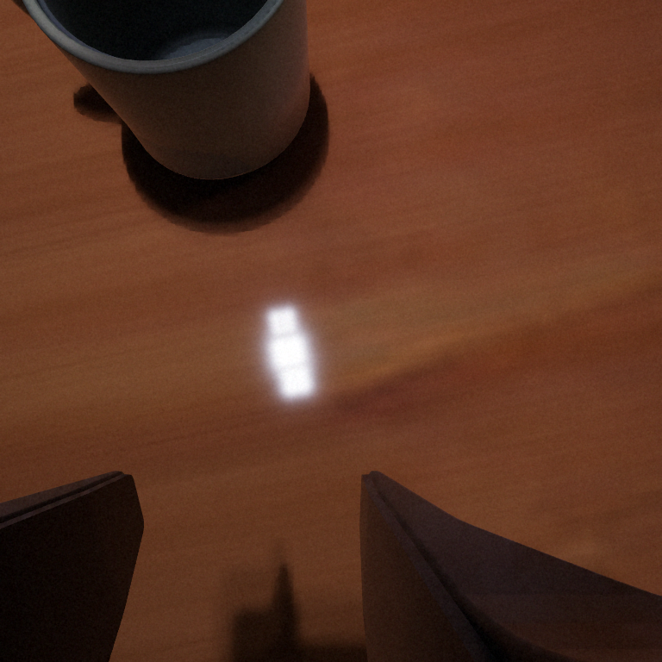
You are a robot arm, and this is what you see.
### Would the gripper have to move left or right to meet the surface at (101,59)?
Left.

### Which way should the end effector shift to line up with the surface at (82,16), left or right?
Left.

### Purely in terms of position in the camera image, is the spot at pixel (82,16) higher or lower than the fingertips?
Higher.

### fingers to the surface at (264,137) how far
~18.6 centimetres.

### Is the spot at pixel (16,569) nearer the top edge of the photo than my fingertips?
No.

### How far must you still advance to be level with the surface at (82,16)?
~18.5 centimetres.

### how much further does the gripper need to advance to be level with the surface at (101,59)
~13.1 centimetres.

